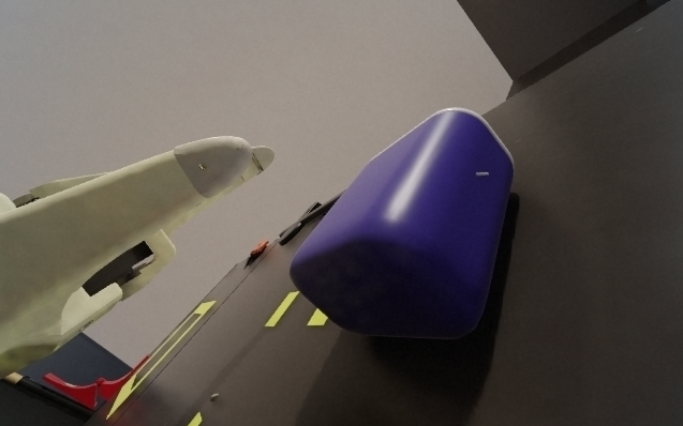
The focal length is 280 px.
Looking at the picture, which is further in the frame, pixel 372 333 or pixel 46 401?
pixel 46 401

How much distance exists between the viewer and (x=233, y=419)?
0.091m

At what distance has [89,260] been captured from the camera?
60 mm

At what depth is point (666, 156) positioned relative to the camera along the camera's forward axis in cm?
4.9

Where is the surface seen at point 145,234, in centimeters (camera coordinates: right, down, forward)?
(-4.5, 0.5, 6.5)

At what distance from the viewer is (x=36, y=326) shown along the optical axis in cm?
7.0

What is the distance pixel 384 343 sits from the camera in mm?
66

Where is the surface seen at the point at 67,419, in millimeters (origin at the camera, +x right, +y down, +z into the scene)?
(-367, 276, 376)

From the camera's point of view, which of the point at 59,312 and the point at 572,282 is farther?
the point at 59,312

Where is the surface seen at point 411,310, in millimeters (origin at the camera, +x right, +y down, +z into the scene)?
(12, 17, 48)

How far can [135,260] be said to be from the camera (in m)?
0.108

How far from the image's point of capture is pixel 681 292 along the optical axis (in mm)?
34

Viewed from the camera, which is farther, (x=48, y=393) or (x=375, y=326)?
(x=48, y=393)

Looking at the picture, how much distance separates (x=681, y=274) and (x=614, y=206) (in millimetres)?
17

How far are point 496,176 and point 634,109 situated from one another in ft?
0.120

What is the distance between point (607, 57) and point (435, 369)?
115 mm

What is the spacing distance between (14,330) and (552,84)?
178mm

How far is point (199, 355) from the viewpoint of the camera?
0.192 meters

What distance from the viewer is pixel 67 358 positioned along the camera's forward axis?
0.540 m

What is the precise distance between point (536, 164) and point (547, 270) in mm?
39

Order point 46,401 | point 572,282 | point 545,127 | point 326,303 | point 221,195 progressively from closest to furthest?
point 572,282
point 326,303
point 545,127
point 221,195
point 46,401

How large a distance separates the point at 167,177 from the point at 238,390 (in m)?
0.085

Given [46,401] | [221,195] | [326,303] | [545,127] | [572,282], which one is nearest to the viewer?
[572,282]
